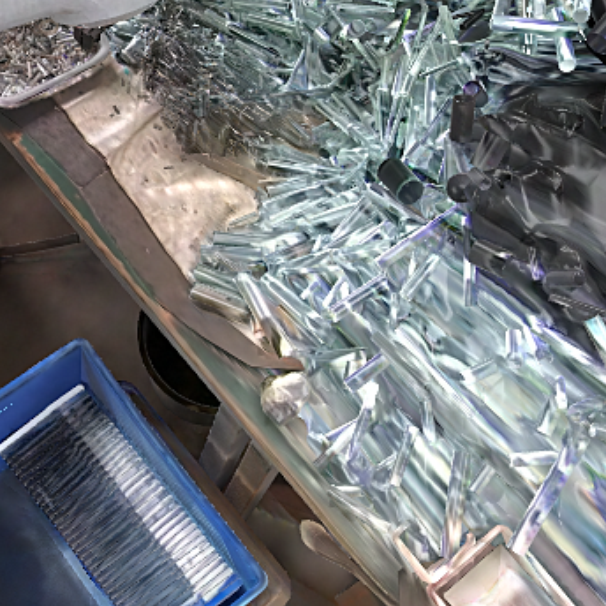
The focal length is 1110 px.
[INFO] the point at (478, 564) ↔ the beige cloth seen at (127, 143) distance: 0.64 m.
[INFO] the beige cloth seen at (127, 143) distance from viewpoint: 1.37 m.
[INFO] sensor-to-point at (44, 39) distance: 1.39 m.
